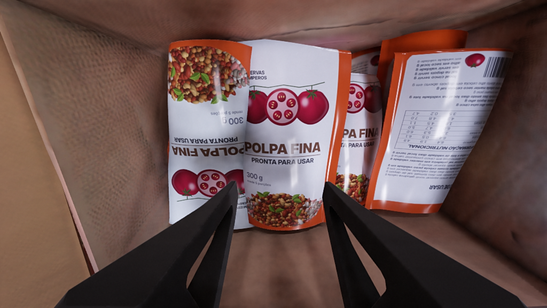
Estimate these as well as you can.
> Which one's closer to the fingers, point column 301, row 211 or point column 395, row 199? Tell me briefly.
It would be point column 301, row 211.
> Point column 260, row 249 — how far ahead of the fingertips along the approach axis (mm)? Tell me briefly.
It's 11 mm.
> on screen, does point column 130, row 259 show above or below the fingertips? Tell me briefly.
In the camera image, point column 130, row 259 is below the fingertips.
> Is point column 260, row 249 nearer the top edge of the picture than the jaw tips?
No.
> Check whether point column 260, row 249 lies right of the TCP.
no
